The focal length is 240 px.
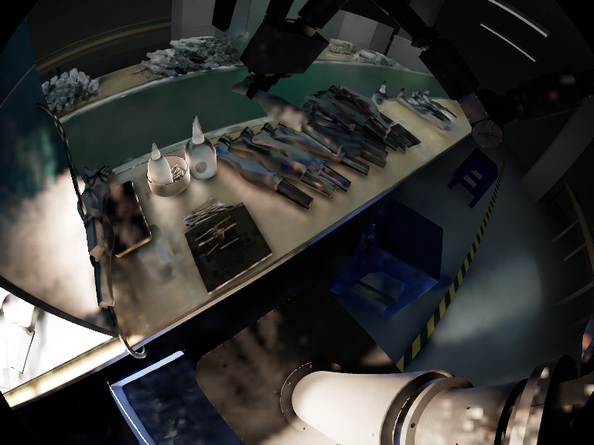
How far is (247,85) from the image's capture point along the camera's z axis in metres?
0.39

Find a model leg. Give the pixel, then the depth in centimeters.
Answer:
(360, 116), 60.2 centimeters

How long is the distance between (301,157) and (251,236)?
202 mm

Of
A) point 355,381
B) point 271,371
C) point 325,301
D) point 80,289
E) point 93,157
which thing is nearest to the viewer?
point 80,289

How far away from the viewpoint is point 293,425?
0.51 meters

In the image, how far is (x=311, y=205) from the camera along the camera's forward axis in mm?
441

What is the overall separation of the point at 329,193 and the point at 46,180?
0.48 metres

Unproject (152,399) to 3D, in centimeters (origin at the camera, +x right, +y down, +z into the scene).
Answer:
(-61.0, 75.0, 65.9)

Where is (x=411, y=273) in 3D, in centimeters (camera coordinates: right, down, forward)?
(44.5, 19.9, 82.3)

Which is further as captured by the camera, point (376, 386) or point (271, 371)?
point (271, 371)

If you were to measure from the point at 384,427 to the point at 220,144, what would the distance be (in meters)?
0.57

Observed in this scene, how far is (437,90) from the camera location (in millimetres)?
1525

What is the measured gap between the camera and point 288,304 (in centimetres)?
74.9

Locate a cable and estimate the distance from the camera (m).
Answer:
[67, 147], 0.221 m

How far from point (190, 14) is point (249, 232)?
1.73 m

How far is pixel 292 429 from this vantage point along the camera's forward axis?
1.674 ft

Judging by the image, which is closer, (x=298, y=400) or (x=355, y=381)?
(x=355, y=381)

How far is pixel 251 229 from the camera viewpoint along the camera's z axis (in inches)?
15.07

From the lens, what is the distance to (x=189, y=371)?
0.78 meters
